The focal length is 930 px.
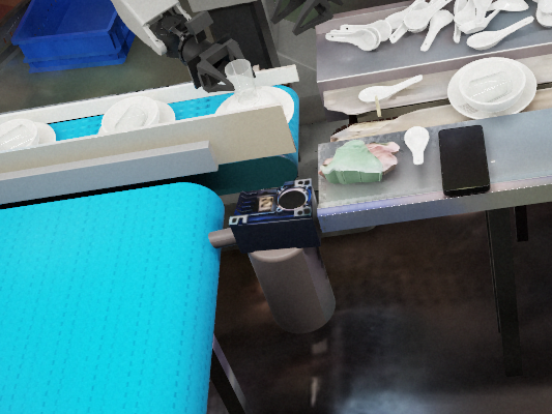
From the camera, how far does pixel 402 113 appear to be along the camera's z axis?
175.3 cm

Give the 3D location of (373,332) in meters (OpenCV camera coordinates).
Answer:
(0.254, 0.328, 2.409)

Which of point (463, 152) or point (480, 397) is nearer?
point (463, 152)

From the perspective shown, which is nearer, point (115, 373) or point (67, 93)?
point (115, 373)

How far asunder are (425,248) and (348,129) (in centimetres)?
90.2

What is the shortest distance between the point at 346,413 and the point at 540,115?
984 mm

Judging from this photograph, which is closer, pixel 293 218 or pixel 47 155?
pixel 293 218

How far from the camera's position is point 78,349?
1484mm

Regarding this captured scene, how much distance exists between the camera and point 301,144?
2613 millimetres

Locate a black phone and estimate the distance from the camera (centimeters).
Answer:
(463, 178), 151.0 centimeters

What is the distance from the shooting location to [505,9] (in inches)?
70.28

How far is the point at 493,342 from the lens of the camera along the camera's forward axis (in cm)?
230.4

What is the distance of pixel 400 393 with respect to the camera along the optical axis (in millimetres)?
2268

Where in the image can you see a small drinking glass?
(237, 71)

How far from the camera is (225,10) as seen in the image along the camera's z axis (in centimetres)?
220.6

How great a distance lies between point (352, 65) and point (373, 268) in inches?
34.64

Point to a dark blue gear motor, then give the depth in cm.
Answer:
(270, 229), 156.1 cm

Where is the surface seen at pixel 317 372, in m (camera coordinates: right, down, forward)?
(0.106, 0.423, 2.367)

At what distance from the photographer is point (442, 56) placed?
176.0 cm

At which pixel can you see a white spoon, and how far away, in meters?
(440, 20), 1.801 meters

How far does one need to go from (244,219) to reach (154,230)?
0.176 m

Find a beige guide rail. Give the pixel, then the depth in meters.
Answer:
[266, 121], 1.612 meters
